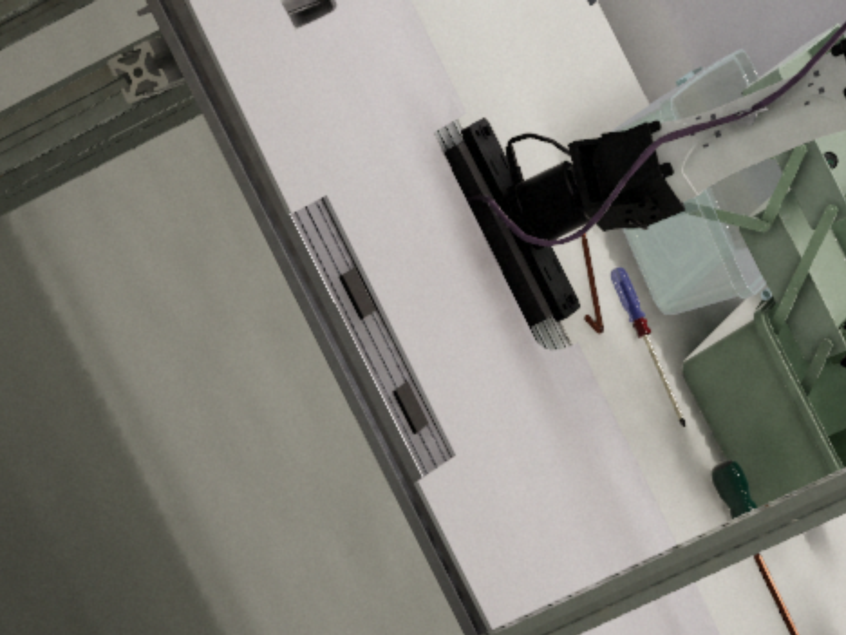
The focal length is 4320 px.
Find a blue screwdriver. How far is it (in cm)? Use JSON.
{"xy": [640, 326], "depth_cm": 429.4}
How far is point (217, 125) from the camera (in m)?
3.524
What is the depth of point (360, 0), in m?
3.928
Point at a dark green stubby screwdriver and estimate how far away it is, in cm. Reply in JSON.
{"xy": [731, 487], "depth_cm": 429.8}
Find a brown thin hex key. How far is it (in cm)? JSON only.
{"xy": [593, 324], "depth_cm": 417.2}
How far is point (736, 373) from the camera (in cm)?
436.7
